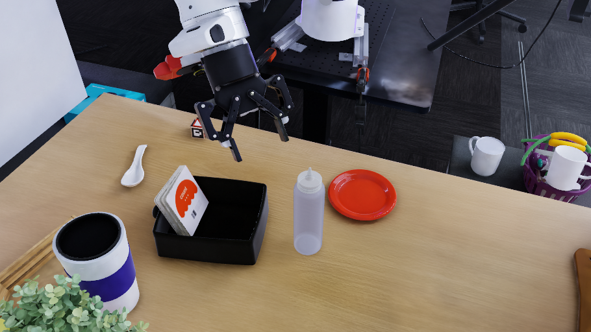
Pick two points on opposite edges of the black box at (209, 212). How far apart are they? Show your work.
Physical size ≈ 15.4 cm
Edge pixels: (205, 261), (213, 177)
Apparent size = √((213 − 205)² + (261 − 177)²) = 84 px
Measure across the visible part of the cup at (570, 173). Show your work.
Physical size ≈ 9.9 cm
Edge pixels: (565, 190), (579, 149)
Apparent size = √((579 − 565)² + (190 − 149)²) = 43 px
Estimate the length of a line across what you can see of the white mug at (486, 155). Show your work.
Physical size ≈ 10.0 cm
Edge pixels: (485, 176), (487, 136)
Apparent size = √((487 − 485)² + (176 − 136)²) = 40 px
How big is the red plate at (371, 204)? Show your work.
Physical size ≈ 13.7 cm
Edge pixels: (328, 194), (396, 194)
Apparent size = 396 − 328 = 68 px
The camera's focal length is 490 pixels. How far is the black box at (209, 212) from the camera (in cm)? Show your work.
Depth = focal length × physical size / apparent size = 490 × 15.4 / 84 = 89.8 cm
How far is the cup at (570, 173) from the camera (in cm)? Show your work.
Depth = focal length × physical size / apparent size = 490 × 9.9 / 43 = 112.8 cm
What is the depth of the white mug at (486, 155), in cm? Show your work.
Depth = focal length × physical size / apparent size = 490 × 10.0 / 40 = 122.5 cm
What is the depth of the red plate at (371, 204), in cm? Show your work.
Depth = focal length × physical size / apparent size = 490 × 13.7 / 68 = 98.7 cm
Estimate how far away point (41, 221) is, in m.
0.872
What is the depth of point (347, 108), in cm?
235.8
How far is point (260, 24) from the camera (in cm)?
141.1
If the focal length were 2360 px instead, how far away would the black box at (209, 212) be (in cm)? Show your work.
Depth = focal length × physical size / apparent size = 2360 × 15.4 / 84 = 432.7 cm
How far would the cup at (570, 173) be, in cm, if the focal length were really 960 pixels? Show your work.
Depth = focal length × physical size / apparent size = 960 × 9.9 / 43 = 221.0 cm
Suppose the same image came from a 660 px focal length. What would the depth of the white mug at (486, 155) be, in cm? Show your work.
Depth = focal length × physical size / apparent size = 660 × 10.0 / 40 = 165.0 cm
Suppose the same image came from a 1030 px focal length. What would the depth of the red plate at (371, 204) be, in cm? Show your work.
Depth = focal length × physical size / apparent size = 1030 × 13.7 / 68 = 207.5 cm
